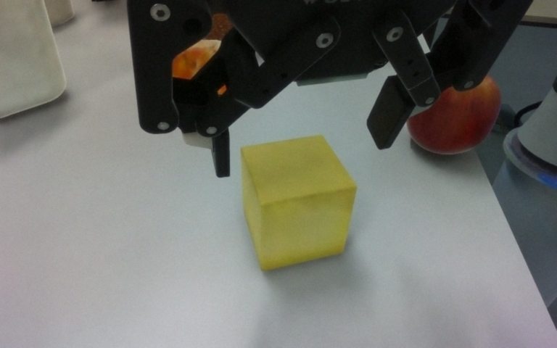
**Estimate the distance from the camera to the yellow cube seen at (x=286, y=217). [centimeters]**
About 21.7 centimetres

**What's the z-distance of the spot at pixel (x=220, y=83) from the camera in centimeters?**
About 15.8 centimetres

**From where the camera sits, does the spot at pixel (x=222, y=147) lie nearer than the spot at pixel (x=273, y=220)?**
Yes

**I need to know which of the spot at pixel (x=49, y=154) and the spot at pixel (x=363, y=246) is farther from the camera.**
The spot at pixel (x=49, y=154)

